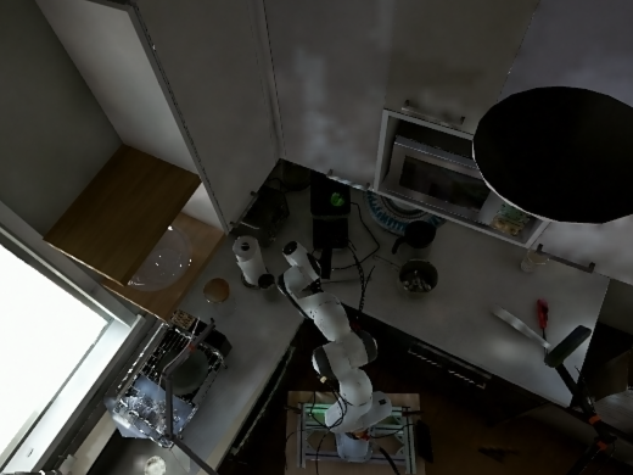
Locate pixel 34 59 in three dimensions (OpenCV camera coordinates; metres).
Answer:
(-0.725, -0.453, 1.068)

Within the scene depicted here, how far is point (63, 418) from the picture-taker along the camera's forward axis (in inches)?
64.76

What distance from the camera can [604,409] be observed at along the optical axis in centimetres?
205.1

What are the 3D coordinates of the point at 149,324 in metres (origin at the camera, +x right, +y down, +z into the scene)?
(-0.823, 0.424, 1.982)

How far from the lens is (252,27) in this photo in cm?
134.9

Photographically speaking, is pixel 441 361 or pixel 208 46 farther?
pixel 441 361

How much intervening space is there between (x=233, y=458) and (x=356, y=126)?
5.028ft

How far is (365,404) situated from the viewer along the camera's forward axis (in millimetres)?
1455

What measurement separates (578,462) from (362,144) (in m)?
1.201

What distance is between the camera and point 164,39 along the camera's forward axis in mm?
1029

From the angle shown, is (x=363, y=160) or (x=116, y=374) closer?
(x=363, y=160)

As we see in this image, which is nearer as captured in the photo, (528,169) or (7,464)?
(528,169)

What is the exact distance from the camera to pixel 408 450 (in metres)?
1.847

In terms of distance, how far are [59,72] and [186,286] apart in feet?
2.556

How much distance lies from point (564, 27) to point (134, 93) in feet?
3.301

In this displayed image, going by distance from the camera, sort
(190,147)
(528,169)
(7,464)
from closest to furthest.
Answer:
(528,169), (190,147), (7,464)

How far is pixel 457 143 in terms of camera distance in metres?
1.492

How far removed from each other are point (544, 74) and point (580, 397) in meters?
0.958

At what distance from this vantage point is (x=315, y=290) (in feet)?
6.119

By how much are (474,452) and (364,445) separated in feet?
3.590

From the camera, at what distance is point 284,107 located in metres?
1.616

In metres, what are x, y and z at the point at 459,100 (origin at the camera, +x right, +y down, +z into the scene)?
(0.369, -0.360, 1.267)

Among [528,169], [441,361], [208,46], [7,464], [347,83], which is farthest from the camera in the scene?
[441,361]
